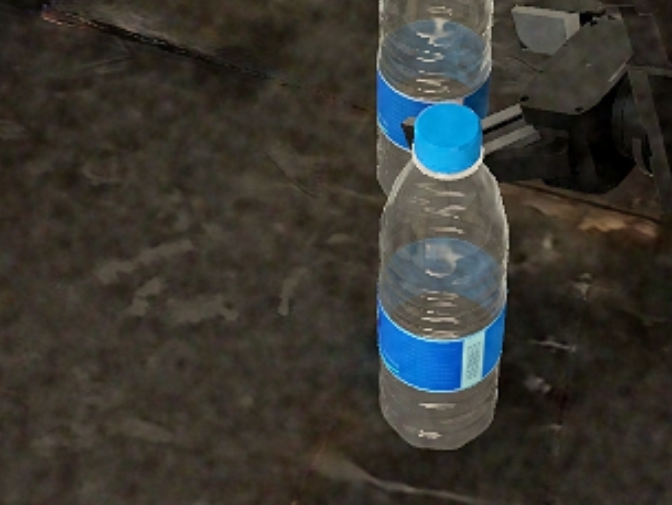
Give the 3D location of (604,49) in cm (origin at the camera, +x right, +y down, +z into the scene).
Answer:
(13.9, -10.5, 81.4)

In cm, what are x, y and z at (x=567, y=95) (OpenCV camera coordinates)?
(11.7, -7.9, 79.4)

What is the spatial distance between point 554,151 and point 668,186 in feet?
0.205

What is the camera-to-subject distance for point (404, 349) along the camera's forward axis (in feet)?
2.545

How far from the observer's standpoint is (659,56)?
743 mm

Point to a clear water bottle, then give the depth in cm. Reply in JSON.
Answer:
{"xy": [419, 323], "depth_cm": 75.3}

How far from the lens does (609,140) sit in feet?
2.612

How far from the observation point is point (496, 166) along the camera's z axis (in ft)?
2.649

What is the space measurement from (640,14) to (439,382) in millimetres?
205

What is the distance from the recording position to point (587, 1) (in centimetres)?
88.1

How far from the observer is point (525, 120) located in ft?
2.646

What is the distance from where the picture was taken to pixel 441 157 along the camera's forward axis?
0.683m

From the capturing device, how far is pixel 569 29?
0.863 m

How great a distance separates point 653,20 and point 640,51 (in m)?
0.023
